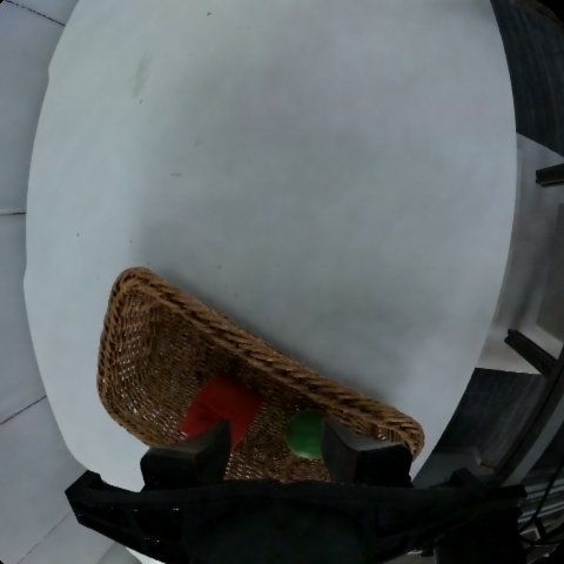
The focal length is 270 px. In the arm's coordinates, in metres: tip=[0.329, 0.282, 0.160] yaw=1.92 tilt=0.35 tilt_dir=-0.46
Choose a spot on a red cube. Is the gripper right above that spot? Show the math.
Red cube: at (215, 396)
Spot straight below the gripper: (296, 378)
Gap right in the picture ~ -0.062 m
Gap up in the picture ~ -0.009 m
Picture right, in the arm's axes = (cos(yaw), sin(yaw)) = (cos(1.92), sin(1.92)) = (-0.342, 0.940)
Picture up, in the arm's axes = (-sin(yaw), cos(yaw)) = (-0.940, -0.342)
Move = gap right * picture right + gap up * picture up = -0.062 * (-0.342, 0.940) + (-0.009) * (-0.940, -0.342) = (0.030, -0.055) m
Goal = tip + move = (0.329, 0.282) + (0.030, -0.055) = (0.359, 0.227) m
Length of the move = sqrt(0.030**2 + (-0.055)**2) = 0.063 m
Lined up (within 0.02 m)? 0.063 >= 0.02, so no
